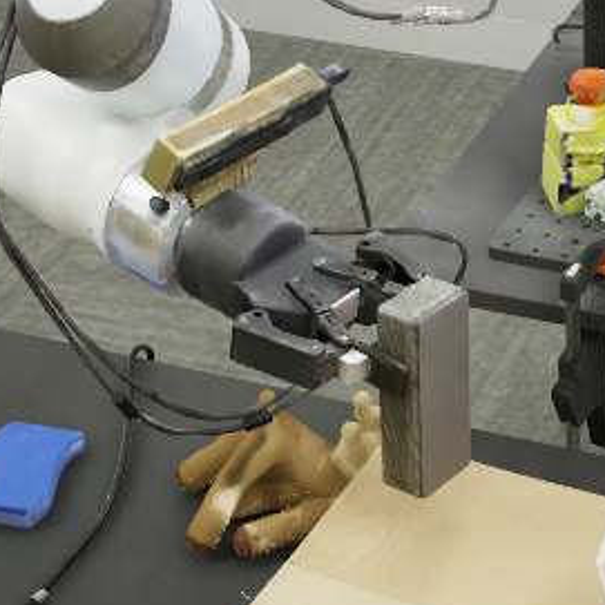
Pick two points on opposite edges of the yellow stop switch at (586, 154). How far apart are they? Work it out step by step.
Real size ≈ 11.9 cm
Endpoints: (586, 69), (586, 204)
Size in pixels = 204 - 69 = 135 px
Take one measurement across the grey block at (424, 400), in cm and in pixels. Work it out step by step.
Real size ≈ 13.3 cm
Endpoints: (422, 279), (426, 497)
Size in pixels = √((426 - 422)² + (497 - 279)²) = 218 px
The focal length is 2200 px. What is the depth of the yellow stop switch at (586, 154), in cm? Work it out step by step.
Depth = focal length × real size / size in pixels = 2200 × 11.9 / 135 = 193.9 cm
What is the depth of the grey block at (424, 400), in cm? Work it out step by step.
Depth = focal length × real size / size in pixels = 2200 × 13.3 / 218 = 134.2 cm
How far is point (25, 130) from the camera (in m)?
1.398
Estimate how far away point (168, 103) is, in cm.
138.7
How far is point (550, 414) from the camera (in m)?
3.129
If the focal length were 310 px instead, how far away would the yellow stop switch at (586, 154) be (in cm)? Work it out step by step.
Depth = focal length × real size / size in pixels = 310 × 11.9 / 135 = 27.3 cm
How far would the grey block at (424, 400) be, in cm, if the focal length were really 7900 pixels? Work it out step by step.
Depth = focal length × real size / size in pixels = 7900 × 13.3 / 218 = 482.0 cm
